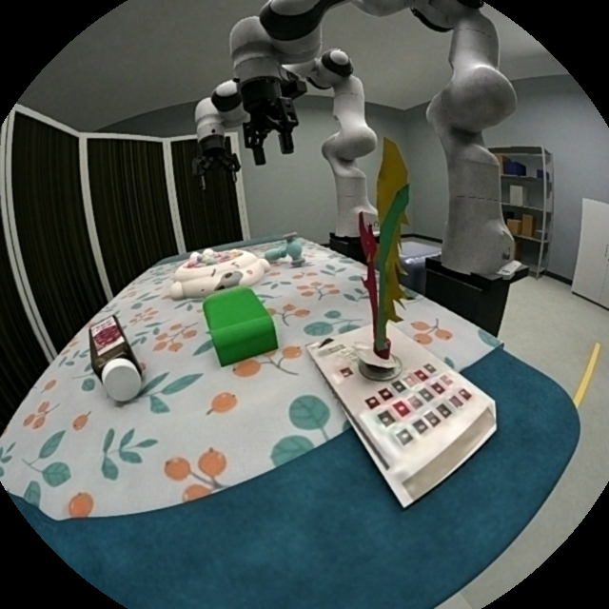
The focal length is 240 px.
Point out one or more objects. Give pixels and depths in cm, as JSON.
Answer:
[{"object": "dark brown bottle", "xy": [102, 334], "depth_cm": 22.7}, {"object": "white printed flat pack", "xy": [395, 415], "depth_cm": 15.4}, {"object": "green toy block", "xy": [235, 331], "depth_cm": 23.4}, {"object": "light blue toy hammer", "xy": [275, 254], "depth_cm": 59.3}]

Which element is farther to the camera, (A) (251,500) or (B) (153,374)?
(B) (153,374)

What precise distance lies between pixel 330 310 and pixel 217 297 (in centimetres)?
15.4

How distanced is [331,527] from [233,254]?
1.746ft

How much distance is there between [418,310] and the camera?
304 millimetres

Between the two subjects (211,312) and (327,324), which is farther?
(327,324)

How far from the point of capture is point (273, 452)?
0.142m

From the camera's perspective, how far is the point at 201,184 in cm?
59.7

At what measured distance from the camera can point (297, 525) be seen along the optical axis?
0.306 ft

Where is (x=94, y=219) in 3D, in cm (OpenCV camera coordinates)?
(-100.4, -40.8, 80.3)

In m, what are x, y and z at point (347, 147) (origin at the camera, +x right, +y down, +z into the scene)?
(0.139, -0.501, 0.657)

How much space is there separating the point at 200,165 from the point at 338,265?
1404 mm

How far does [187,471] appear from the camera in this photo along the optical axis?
0.409 feet

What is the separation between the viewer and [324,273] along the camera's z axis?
491 millimetres

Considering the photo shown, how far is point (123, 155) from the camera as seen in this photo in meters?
0.873

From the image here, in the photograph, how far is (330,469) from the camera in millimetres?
127

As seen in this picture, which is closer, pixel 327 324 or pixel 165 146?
pixel 327 324

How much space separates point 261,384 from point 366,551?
160 mm
